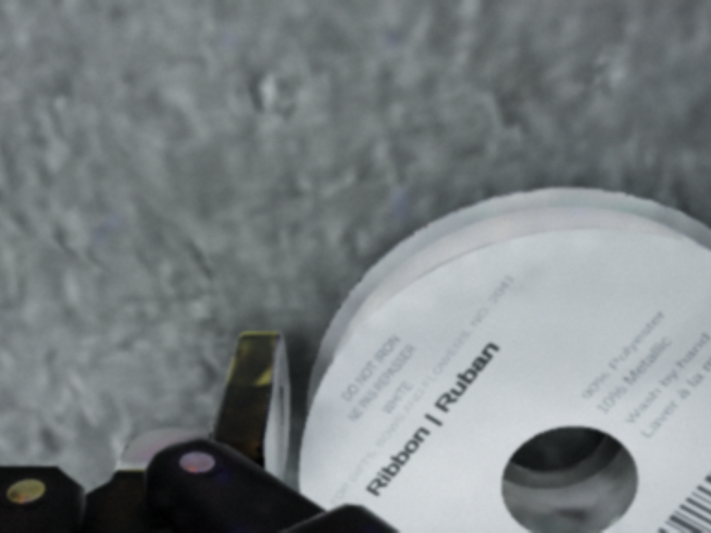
**Relative to the camera, is pixel (x=154, y=86) nearer than pixel (x=19, y=463)? Reply YES or NO.**
YES

**Looking at this photo, what's the depth of pixel (x=598, y=334)? [centimeters] Roughly is fine.**
14

**21 cm: is pixel (x=595, y=37) farther than that from the camera? Reply YES or NO.**
NO

**How far is pixel (x=121, y=171) from where the picture was taken? [centimeters] Roughly is fine.**
15

